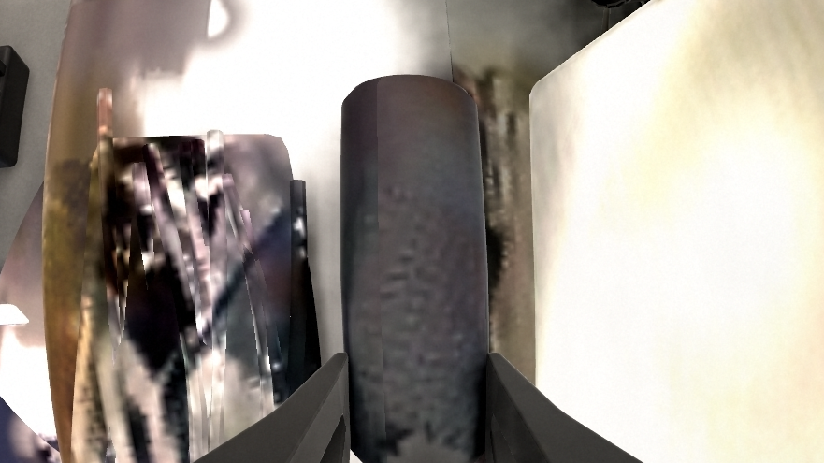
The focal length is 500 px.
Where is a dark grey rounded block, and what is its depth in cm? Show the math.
Pixel: (432, 250)
Opposite edges: (340, 275), (488, 272)
Size in the image = sqrt((488 - 340)^2 + (275 - 272)^2) = 148 px
Physical size: about 3.3 cm
Depth = focal length * physical size / size in the image = 500 * 3.3 / 148 = 11.1 cm
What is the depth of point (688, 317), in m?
0.092
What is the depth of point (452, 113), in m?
0.106
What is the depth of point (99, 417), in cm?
10.8
